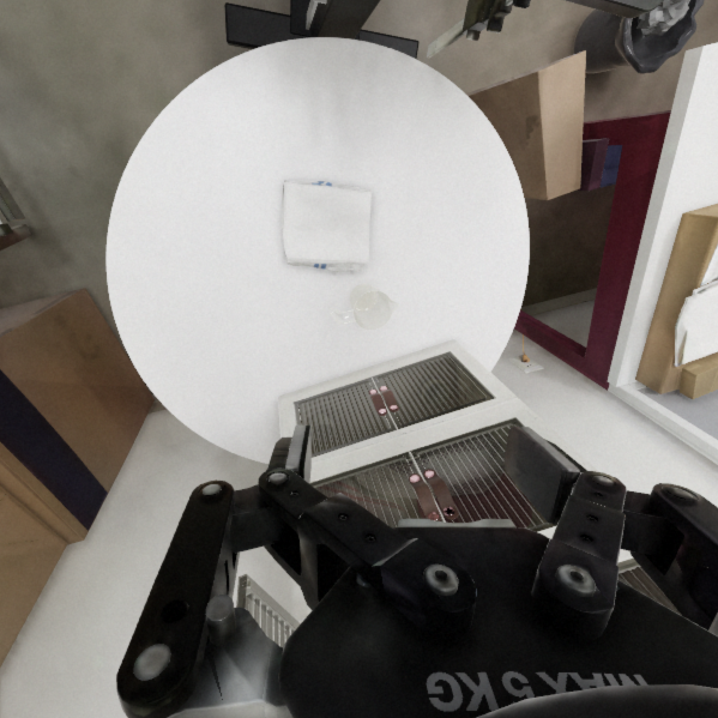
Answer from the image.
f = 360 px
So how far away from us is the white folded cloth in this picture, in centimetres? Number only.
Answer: 68.1
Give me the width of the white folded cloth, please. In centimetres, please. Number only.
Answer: 16.8
